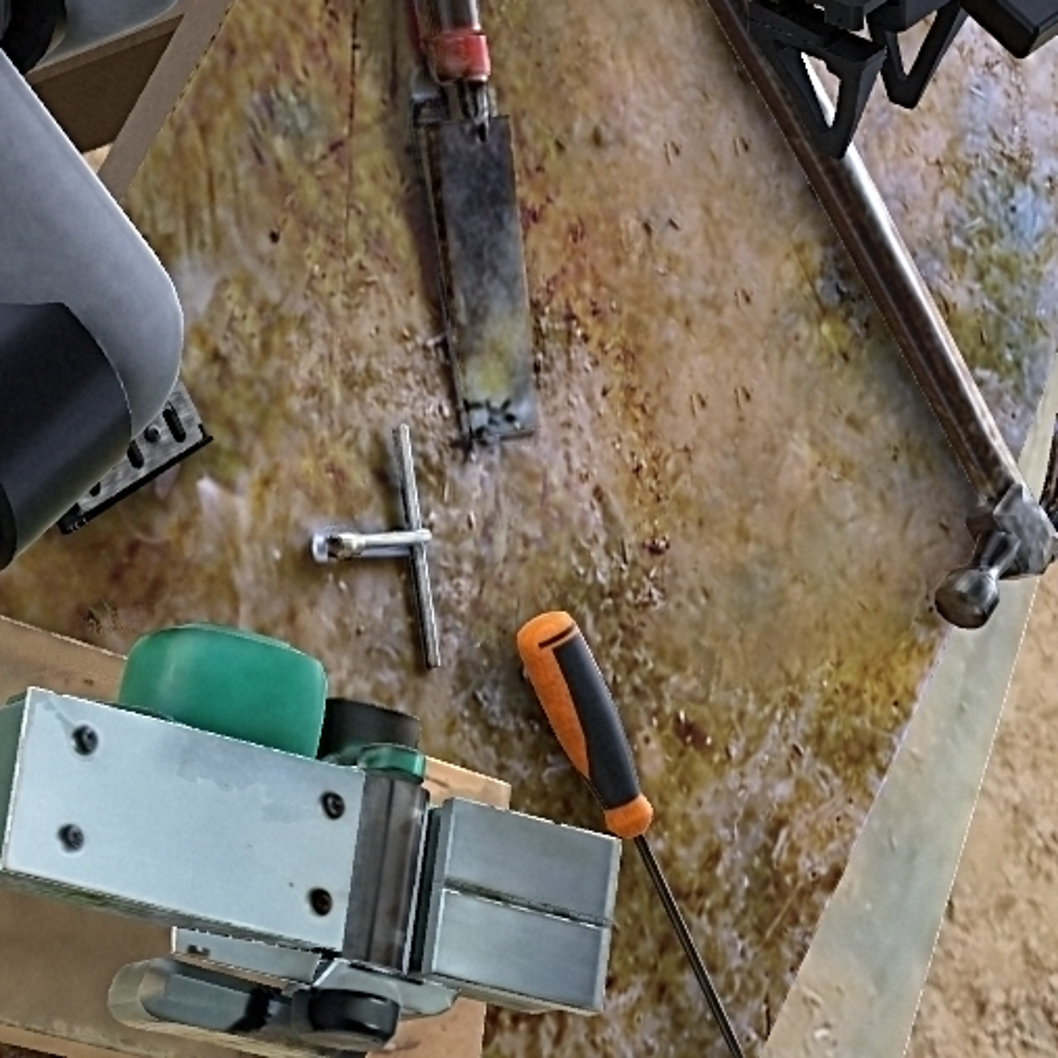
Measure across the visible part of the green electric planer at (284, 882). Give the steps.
True size ≈ 16.0 cm
Edge pixels: (195, 1039), (384, 707)
Size in the image = √((384 − 195)² + (1039 − 707)²) = 382 px
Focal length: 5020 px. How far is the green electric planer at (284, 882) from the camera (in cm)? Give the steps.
Distance = focal length × true size / size in the image = 5020 × 16.0 / 382 = 210.3 cm
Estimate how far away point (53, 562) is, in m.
2.132
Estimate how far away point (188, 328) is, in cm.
219.5
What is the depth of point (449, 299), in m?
2.280
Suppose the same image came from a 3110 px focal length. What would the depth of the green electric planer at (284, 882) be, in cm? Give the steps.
Distance = focal length × true size / size in the image = 3110 × 16.0 / 382 = 130.3 cm
